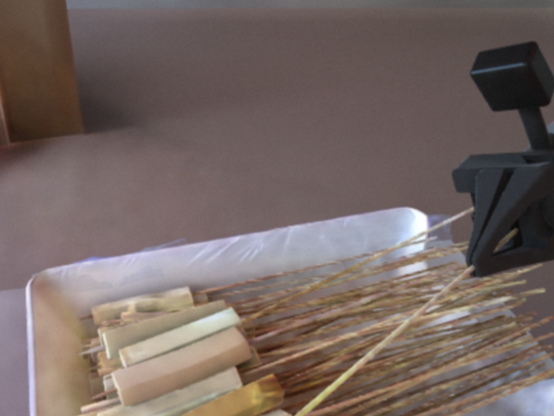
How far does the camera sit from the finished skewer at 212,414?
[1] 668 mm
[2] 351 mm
[2]
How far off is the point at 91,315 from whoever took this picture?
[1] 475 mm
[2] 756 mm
[1]
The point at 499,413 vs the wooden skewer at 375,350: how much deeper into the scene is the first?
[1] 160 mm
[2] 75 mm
[1]
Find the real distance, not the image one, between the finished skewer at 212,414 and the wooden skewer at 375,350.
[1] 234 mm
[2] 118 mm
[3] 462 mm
[2]
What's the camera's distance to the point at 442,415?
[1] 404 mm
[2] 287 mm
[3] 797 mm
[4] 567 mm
[1]
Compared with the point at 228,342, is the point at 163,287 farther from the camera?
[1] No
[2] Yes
[2]
